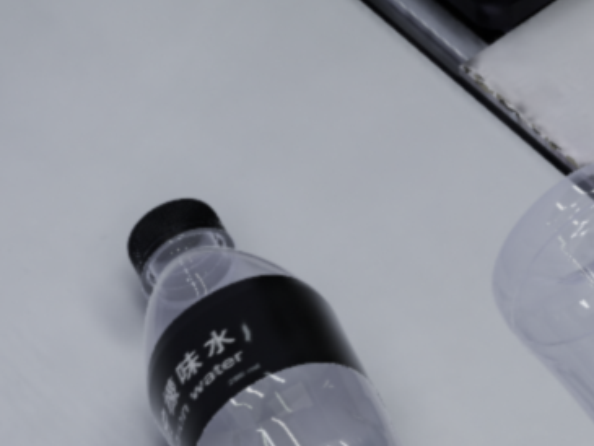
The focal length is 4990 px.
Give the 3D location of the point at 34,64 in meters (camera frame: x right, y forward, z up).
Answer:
(-0.084, 1.613, 0.051)

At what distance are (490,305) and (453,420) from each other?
46 mm

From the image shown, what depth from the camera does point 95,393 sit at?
1.527 meters

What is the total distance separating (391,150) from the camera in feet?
5.182

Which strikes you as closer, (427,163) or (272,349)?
(272,349)

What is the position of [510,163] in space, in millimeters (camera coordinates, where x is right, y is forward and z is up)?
(67, 1573, 19)

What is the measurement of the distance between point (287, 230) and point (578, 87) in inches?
4.18

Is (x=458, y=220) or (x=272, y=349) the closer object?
(x=272, y=349)

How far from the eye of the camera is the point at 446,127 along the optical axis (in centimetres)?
158.4

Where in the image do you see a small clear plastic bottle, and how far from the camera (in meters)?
(259,428), 1.434 meters

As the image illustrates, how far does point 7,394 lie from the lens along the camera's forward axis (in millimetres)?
1529

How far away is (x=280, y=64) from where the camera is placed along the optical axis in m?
1.605

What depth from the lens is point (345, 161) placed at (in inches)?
62.12

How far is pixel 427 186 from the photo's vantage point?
5.148 ft

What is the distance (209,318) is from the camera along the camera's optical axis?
146.2cm

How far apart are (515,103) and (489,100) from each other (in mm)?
11

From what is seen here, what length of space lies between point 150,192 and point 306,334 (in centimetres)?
13.8
